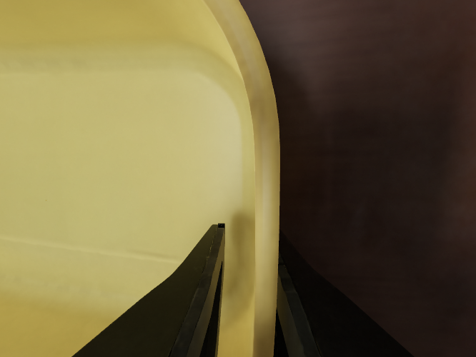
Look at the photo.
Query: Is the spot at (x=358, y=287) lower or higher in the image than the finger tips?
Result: The spot at (x=358, y=287) is lower in the image.
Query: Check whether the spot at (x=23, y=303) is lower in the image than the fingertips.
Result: Yes.
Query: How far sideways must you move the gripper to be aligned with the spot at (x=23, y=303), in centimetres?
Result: Roughly 13.1 centimetres left for the spot at (x=23, y=303).
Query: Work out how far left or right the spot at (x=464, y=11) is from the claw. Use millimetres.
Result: Maybe 81 millimetres right.
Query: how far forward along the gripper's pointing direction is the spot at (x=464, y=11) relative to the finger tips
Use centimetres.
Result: Estimated 3.0 centimetres.
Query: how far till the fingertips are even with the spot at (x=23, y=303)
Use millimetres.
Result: Around 12 millimetres to go.
